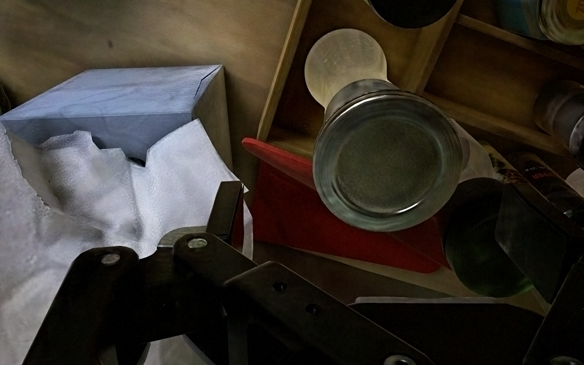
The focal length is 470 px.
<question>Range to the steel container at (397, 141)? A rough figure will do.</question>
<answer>approx. 20 cm</answer>
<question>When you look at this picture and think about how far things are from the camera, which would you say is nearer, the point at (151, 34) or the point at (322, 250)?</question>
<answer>the point at (151, 34)</answer>
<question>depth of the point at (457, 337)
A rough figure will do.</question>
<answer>approx. 9 cm</answer>
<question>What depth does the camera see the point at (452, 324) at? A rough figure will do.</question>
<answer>approx. 9 cm</answer>
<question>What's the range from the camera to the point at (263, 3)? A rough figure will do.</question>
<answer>approx. 36 cm</answer>
